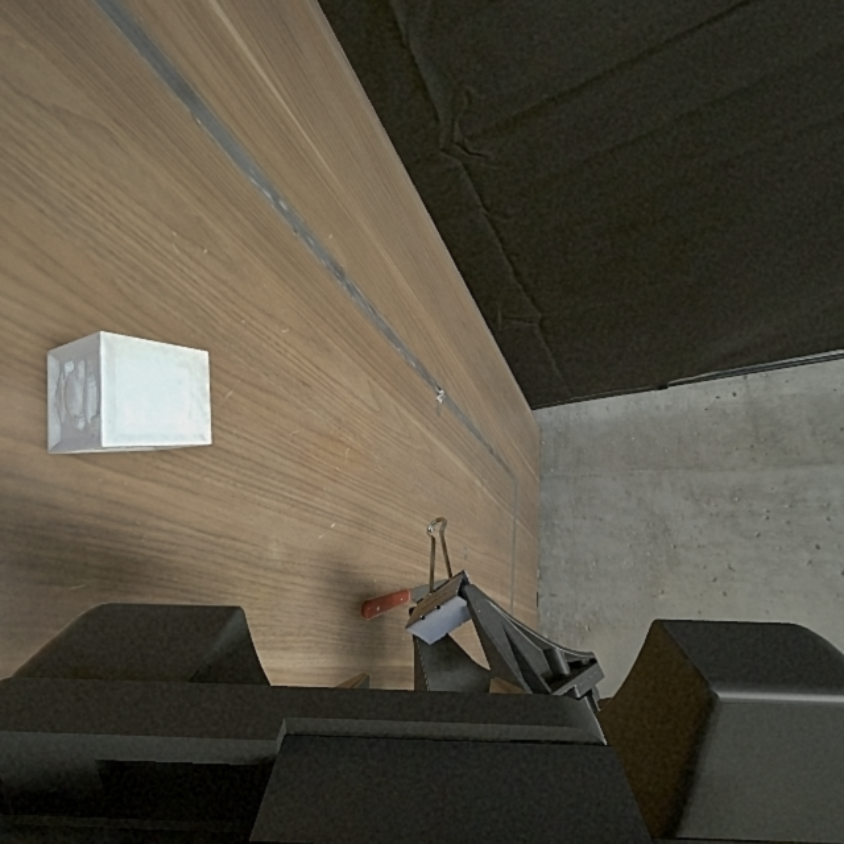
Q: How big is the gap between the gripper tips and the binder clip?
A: Looks like 5.6 inches.
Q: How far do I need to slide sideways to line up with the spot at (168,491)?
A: It comes to 6.4 inches to the left.
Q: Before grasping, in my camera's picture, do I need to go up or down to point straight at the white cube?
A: Up.
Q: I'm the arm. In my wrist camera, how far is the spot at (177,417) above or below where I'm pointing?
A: That's 2.8 inches up, gripper frame.
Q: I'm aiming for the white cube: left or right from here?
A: I'm going with left.
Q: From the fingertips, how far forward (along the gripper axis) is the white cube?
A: 2.9 inches from the fingertips.
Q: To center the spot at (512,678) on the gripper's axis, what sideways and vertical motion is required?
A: It's 2.0 inches to the right and 3.6 inches down.
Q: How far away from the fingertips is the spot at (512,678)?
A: About 5.2 inches.
